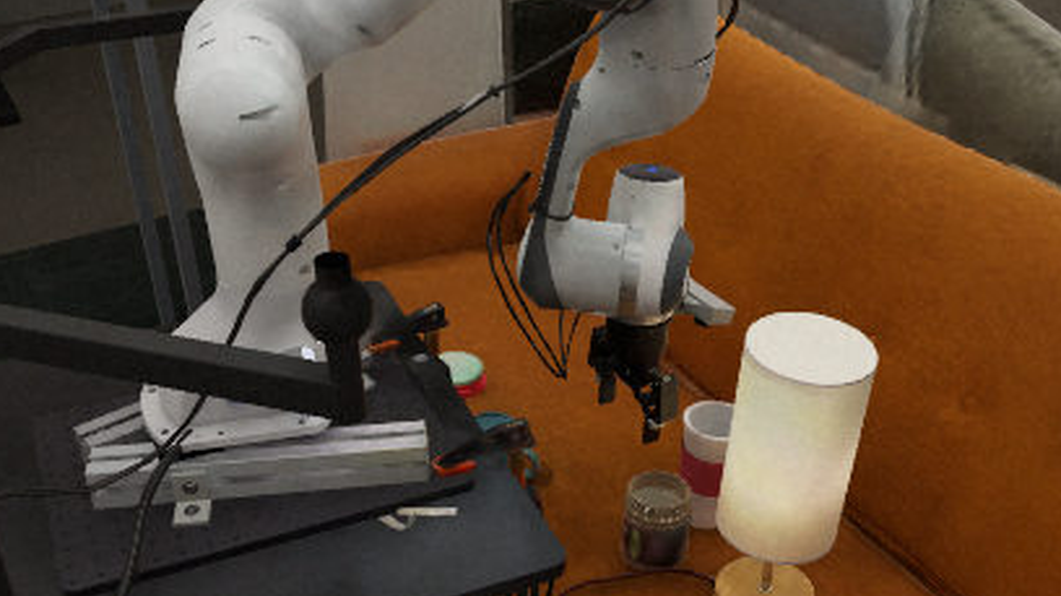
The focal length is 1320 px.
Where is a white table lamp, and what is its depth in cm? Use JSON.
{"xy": [784, 360], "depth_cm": 149.7}
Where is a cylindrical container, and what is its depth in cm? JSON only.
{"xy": [656, 501], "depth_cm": 170.3}
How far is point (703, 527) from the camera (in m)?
1.741
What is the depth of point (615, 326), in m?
1.530
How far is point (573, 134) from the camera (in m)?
1.283
